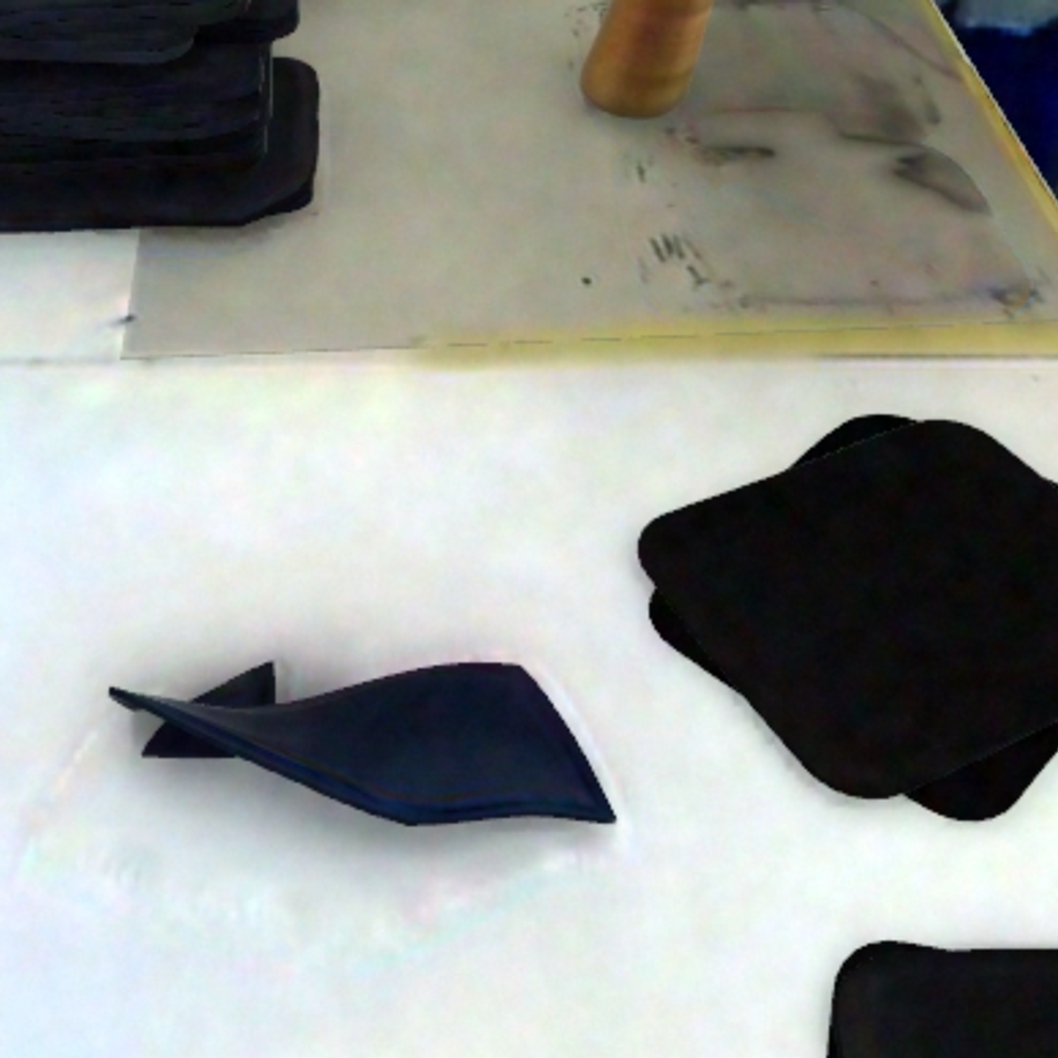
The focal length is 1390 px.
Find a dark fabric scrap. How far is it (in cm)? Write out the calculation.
Position in the image: (440, 773)
Endpoints: (150, 740), (580, 745)
Size in pixels = sqrt((580 - 150)**2 + (745 - 740)**2) = 430 px
Physical size ~ 11.1 cm
Distance from the camera = focal length * physical size / size in pixels = 1390 * 11.1 / 430 = 35.9 cm
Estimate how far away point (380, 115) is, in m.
0.572
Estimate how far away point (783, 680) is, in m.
0.378
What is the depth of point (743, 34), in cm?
62.4
